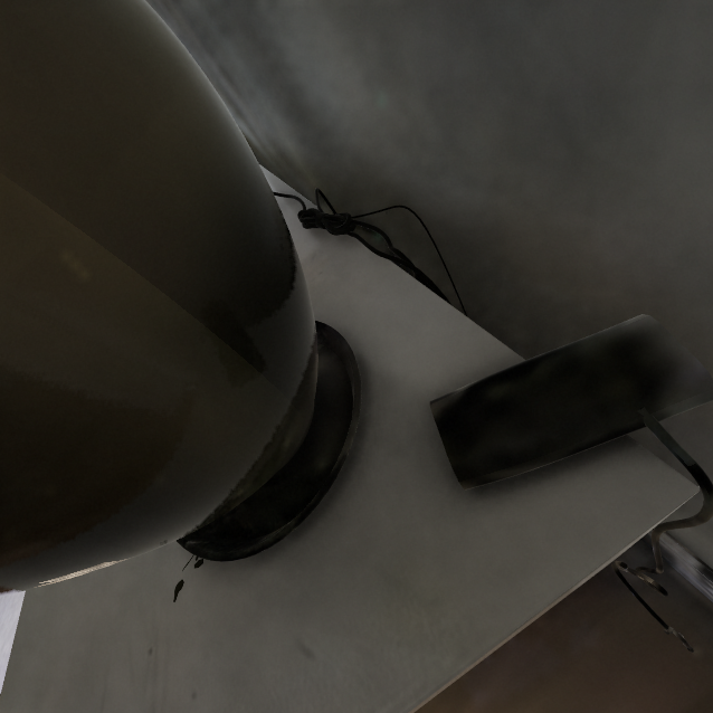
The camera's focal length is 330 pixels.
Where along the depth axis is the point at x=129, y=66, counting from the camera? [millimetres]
79
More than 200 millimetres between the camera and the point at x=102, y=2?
No.
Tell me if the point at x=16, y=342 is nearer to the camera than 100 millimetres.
Yes.
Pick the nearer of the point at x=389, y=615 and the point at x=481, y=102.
point at x=389, y=615
